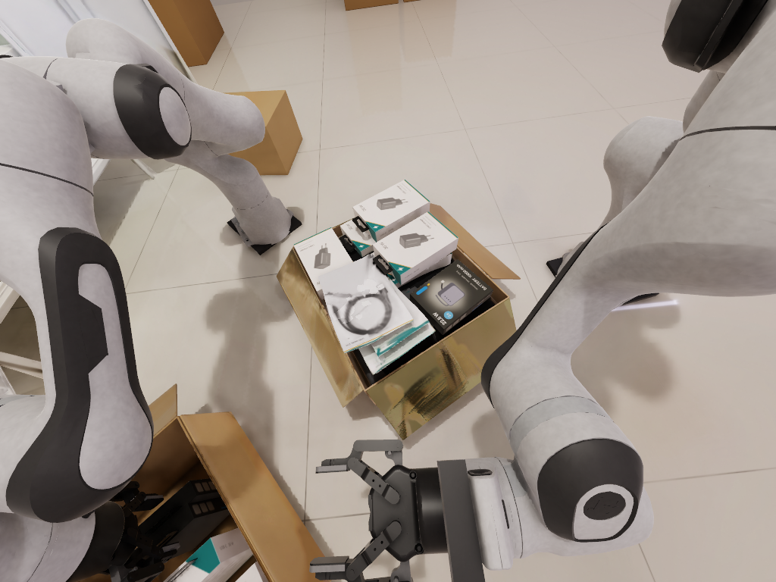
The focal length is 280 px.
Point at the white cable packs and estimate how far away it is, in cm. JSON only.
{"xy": [378, 333], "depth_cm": 47.6}
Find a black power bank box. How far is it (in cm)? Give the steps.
Position in the image: (454, 303)
Edge pixels: (435, 275), (467, 315)
Apparent span = √((467 − 435)² + (315 − 275)²) = 51 px
Physical span ≈ 10.2 cm
Distance from the camera = focal length × physical span / apparent span = 280 × 10.2 / 51 = 56.0 cm
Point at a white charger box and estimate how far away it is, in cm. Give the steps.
Position in the image: (435, 244)
Edge pixels: (380, 269), (445, 226)
Apparent span = √((445 − 380)² + (269 − 226)²) = 78 px
Physical span ≈ 16.7 cm
Distance from the camera = focal length × physical span / apparent span = 280 × 16.7 / 78 = 59.9 cm
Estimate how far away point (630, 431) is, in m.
0.580
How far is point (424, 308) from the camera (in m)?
0.541
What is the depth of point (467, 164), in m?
1.042
